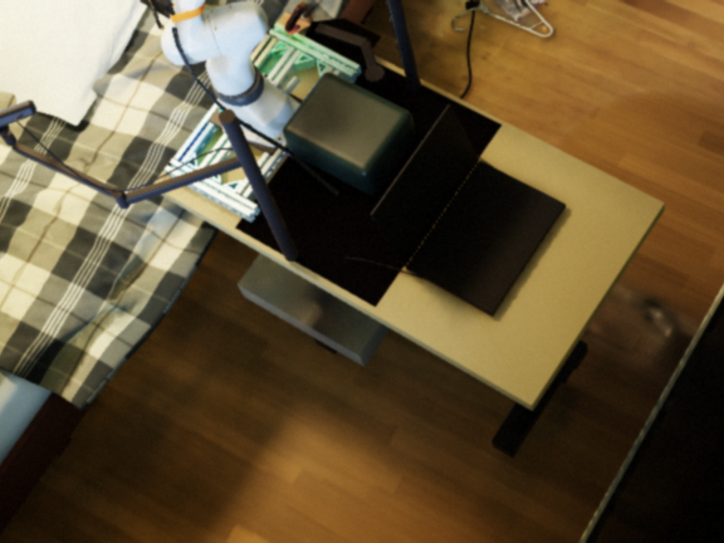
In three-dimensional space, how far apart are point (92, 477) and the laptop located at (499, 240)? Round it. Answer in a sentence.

The actual distance between point (92, 477) and the laptop located at (499, 240) is close to 1.5 m.

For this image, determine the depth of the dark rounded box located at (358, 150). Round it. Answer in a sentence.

Judging by eye, the dark rounded box located at (358, 150) is 3.6 m from the camera.

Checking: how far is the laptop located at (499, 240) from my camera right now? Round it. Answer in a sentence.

The laptop located at (499, 240) is at a depth of 3.6 m.

